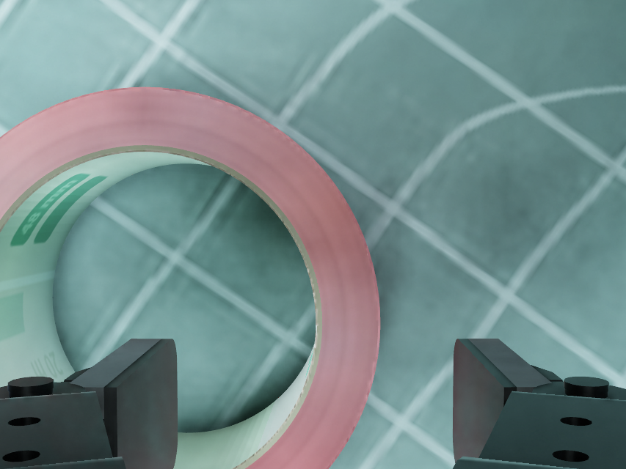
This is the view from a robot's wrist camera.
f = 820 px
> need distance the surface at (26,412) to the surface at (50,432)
0.7 cm
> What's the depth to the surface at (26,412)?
6.9 cm
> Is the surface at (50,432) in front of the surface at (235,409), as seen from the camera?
yes
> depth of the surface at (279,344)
22.3 cm
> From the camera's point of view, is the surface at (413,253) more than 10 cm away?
yes
